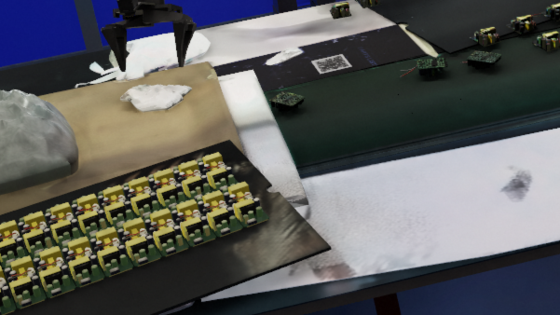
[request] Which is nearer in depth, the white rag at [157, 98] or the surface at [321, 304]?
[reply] surface at [321, 304]
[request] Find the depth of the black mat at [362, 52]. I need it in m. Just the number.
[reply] 1.76
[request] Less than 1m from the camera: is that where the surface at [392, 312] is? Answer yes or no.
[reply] no
